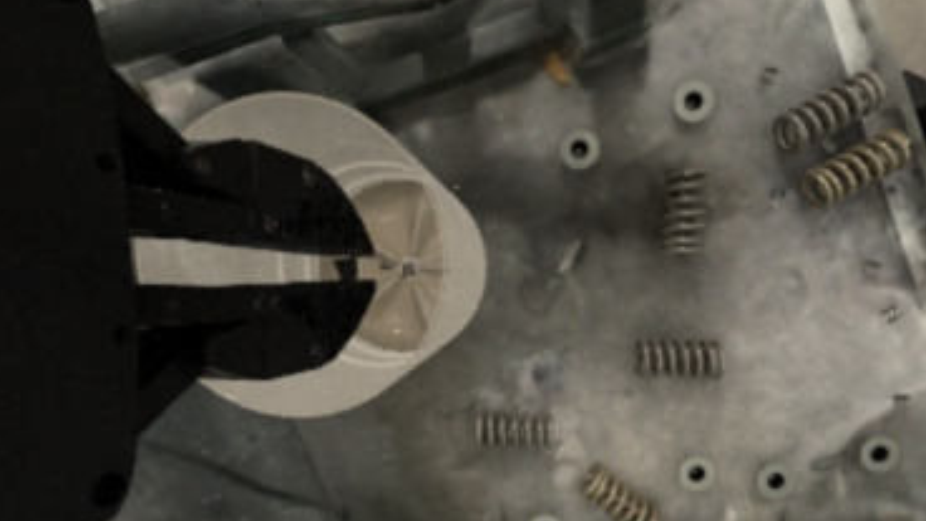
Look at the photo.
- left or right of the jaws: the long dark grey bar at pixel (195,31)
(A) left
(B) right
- (A) left
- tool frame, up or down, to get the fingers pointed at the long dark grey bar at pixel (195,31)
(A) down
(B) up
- (B) up
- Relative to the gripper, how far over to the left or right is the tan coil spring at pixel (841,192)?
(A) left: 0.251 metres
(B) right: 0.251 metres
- (B) right: 0.251 metres
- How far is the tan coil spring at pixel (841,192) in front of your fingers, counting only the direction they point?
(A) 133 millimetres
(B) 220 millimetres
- (A) 133 millimetres
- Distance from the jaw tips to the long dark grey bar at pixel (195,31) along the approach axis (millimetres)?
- 11 millimetres
